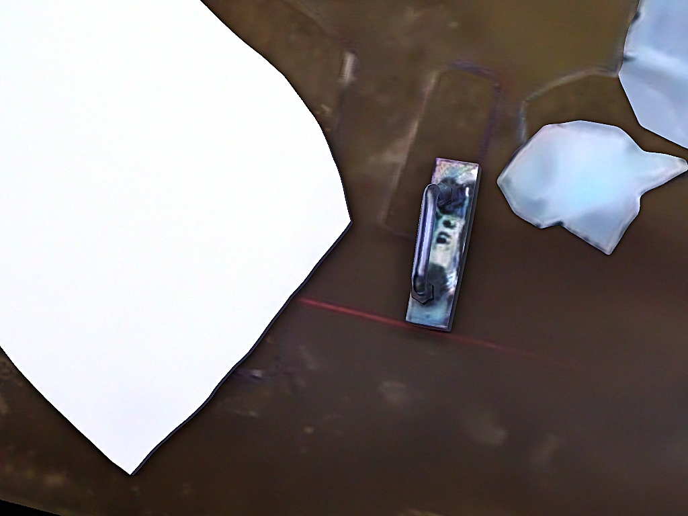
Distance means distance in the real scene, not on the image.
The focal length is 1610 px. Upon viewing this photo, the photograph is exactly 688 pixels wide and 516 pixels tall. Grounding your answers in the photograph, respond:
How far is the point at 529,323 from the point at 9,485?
2.103ft

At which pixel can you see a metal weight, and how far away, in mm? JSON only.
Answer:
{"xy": [457, 184], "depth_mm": 1817}

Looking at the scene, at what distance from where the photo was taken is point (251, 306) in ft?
6.09

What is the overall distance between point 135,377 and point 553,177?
53.5 cm

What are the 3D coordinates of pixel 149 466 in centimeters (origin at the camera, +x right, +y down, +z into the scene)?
(-22.5, 24.1, 185.8)

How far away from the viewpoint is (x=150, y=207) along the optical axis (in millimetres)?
1911

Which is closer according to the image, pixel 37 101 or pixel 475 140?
pixel 475 140

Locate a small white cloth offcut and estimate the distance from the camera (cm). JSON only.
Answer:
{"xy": [597, 189], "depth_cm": 179.4}

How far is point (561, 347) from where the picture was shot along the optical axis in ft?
5.82

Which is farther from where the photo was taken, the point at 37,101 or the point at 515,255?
the point at 37,101

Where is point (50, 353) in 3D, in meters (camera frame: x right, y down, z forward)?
(-0.348, 0.113, 1.904)

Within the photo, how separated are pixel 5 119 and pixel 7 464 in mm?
424

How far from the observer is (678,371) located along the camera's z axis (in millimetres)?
1739

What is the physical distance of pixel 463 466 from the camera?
1.77 m

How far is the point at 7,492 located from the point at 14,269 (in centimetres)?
26.6

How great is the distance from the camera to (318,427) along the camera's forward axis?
1.82 m

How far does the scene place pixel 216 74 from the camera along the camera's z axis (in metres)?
1.93

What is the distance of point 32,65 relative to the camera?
1.99 metres
